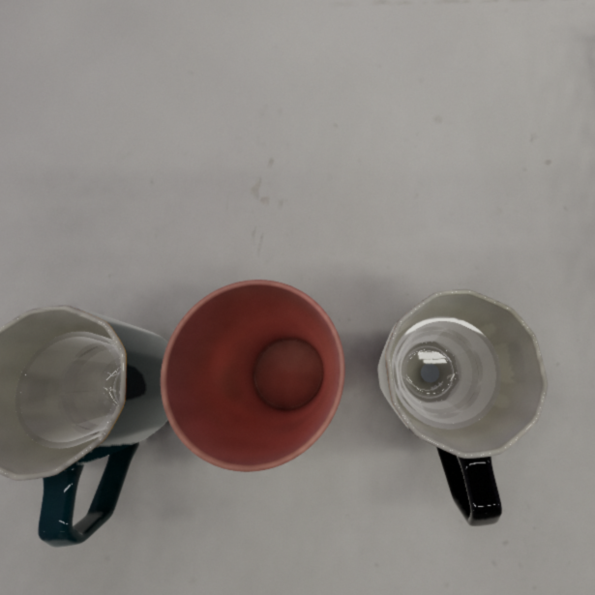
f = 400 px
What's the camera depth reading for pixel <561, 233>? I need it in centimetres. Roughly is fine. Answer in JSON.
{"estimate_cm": 31}
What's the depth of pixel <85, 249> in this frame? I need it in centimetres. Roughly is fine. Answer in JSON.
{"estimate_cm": 36}
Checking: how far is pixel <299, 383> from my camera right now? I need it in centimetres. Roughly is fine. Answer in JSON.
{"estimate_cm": 32}
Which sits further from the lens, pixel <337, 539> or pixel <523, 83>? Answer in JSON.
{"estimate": "pixel <523, 83>"}
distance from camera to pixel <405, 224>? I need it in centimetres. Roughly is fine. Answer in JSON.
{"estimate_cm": 33}
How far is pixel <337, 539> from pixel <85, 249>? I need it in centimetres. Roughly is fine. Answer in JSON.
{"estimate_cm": 31}
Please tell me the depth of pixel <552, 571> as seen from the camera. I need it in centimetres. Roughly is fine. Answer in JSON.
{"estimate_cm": 27}
